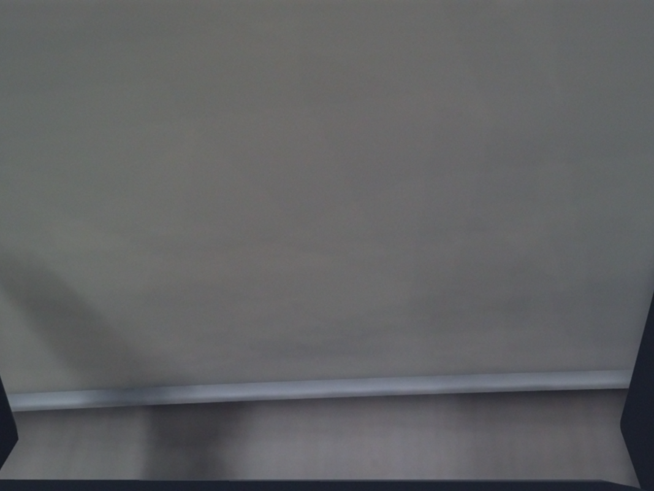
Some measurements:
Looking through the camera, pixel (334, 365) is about 12.6 cm away.
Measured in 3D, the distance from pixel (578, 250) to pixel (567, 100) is 2.5 cm.
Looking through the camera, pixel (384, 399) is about 14.8 cm away.
